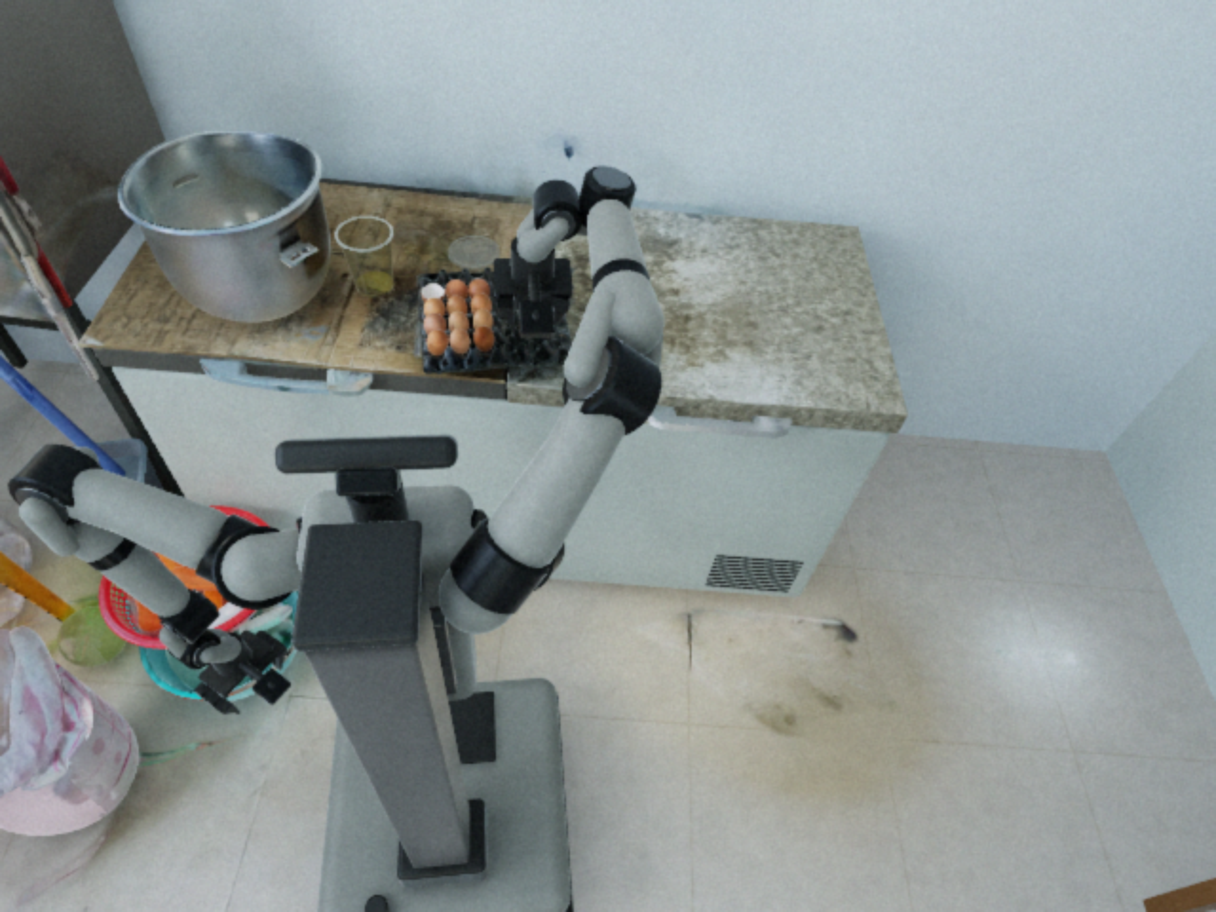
The distance between the lens and the clear plastic cup located at (373, 274) is 5.2 ft.
In reality, the clear plastic cup located at (373, 274) is 0.3 ft wide.
In this photo, of the curved gray bar located at (240, 375) and the clear flat lid located at (474, 247), the one closer to the camera is the curved gray bar.
Between the large steel mixing bowl located at (255, 263) and the flat orange-yellow bar located at (31, 586), the one more in the foreground is the large steel mixing bowl.
The true length of the clear plastic cup located at (373, 274), not its pixel size, is 0.5 ft.
The 3D distance between the flat orange-yellow bar located at (31, 586) and the curved gray bar located at (240, 375) comes to 2.6 ft.
